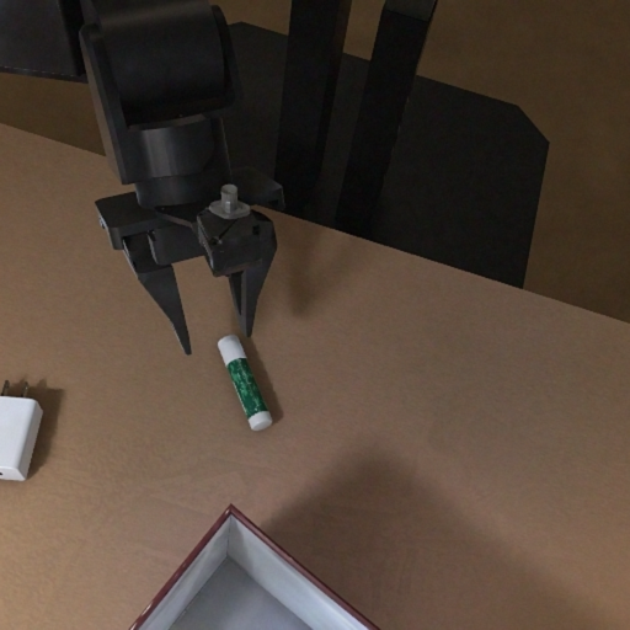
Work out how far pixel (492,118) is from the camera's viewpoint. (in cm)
~117.5 cm

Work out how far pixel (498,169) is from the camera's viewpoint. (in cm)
~112.2 cm

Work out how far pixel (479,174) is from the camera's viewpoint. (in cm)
~111.2 cm

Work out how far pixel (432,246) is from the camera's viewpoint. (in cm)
~103.3 cm

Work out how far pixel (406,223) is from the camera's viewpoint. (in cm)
~104.8 cm

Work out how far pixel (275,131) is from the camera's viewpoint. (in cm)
~110.7 cm

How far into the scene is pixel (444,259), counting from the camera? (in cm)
~102.4 cm

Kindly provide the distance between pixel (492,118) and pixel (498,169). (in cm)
~10.7 cm

